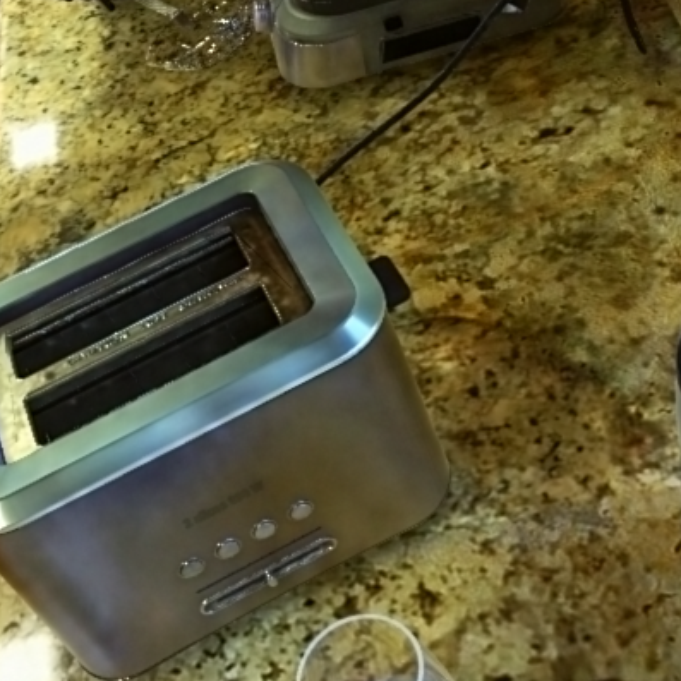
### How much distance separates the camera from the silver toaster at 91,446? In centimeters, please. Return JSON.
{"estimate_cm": 68.4}

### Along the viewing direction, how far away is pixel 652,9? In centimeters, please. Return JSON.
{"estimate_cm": 110.0}

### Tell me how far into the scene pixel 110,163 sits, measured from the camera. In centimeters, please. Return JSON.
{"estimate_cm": 116.9}

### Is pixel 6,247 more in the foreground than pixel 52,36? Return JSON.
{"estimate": true}

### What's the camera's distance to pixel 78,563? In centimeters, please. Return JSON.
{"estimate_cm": 71.4}

